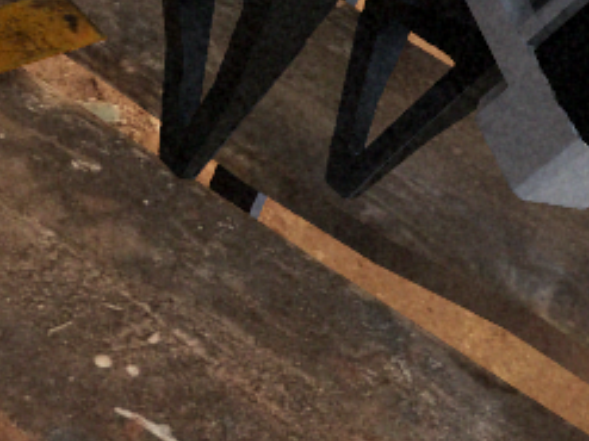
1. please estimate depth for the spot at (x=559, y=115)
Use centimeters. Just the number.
23.7
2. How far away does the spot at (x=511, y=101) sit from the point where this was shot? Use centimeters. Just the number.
24.6
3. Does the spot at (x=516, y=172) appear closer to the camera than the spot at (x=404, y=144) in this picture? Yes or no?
Yes.
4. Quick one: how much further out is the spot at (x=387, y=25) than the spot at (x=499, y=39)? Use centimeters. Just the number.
10.7
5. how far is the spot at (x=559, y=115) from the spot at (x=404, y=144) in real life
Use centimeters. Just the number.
10.4
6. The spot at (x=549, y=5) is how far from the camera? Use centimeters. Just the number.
24.0
